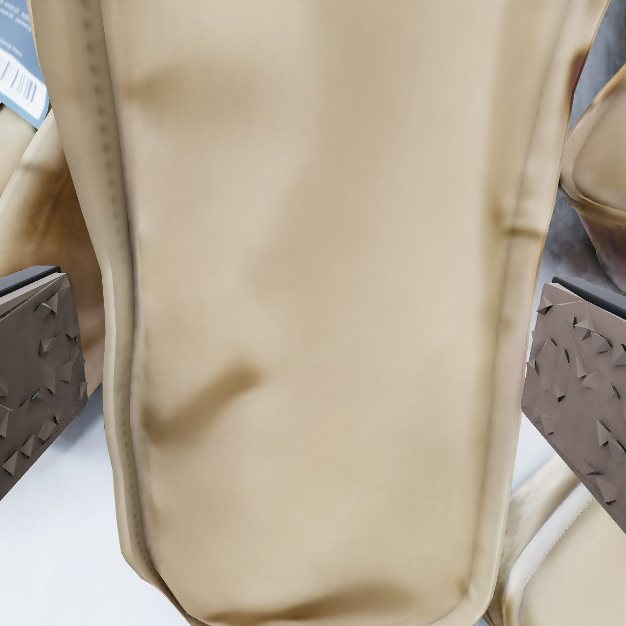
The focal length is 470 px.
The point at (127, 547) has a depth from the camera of 9.8cm.
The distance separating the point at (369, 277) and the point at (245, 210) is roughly 2.7cm.
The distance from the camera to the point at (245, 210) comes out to 7.4cm.
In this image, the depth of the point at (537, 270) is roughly 9.3cm.
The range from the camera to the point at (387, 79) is 7.8cm.
